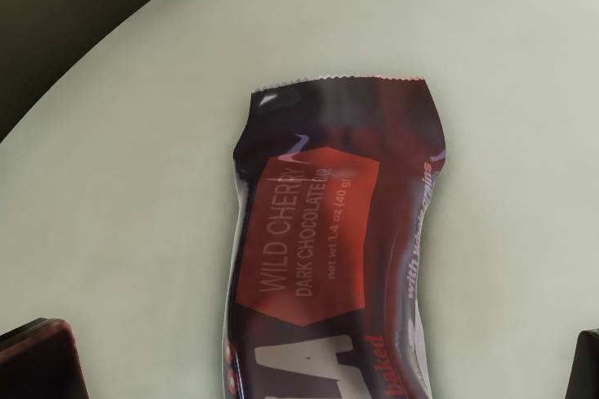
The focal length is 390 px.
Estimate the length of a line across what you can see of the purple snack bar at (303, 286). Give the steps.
True size ≈ 3.9 cm
Endpoints: (227, 288), (416, 285)
Size in the image = √((416 − 227)² + (288 − 285)²) = 189 px
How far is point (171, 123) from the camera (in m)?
0.116
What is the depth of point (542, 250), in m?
0.095
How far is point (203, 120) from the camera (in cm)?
11.7
